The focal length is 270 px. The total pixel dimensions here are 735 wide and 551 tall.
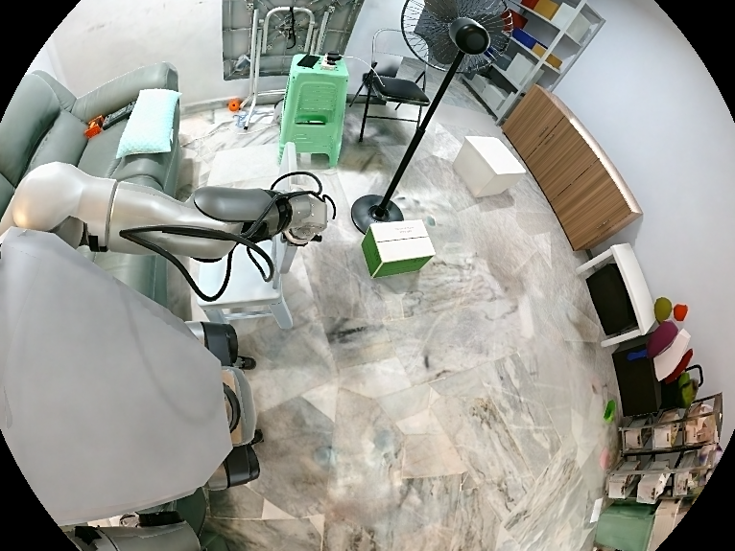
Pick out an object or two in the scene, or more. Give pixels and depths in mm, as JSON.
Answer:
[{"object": "green stool", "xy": [319, 103], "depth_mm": 1166}, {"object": "white box", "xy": [492, 159], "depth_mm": 1588}, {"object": "fan", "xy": [460, 30], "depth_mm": 532}, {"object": "carton", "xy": [386, 243], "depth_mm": 1200}, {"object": "mint pillow", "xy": [154, 105], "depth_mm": 780}, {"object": "folding chair", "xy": [391, 91], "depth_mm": 1429}]

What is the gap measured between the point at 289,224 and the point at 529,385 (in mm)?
1578

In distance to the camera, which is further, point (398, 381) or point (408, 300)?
point (408, 300)

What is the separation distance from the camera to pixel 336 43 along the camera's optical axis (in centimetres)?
134.2

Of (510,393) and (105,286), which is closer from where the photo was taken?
(105,286)

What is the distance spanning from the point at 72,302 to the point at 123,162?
3.778 feet

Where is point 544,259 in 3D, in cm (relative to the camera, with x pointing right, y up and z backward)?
(132.7, 12.3, -176.1)

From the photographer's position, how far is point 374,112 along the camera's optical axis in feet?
6.344

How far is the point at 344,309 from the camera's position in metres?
1.231

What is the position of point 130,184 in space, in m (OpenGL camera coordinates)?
(-0.216, 0.083, -0.174)

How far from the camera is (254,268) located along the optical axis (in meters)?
0.870

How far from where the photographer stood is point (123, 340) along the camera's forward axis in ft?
0.495

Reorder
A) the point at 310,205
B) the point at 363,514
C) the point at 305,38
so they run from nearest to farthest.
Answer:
the point at 310,205 → the point at 363,514 → the point at 305,38

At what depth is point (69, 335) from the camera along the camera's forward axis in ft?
0.321

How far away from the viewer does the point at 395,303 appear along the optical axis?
51.46 inches

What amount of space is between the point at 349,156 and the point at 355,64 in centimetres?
78.7

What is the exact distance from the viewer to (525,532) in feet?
2.983

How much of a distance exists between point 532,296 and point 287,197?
1.729 metres
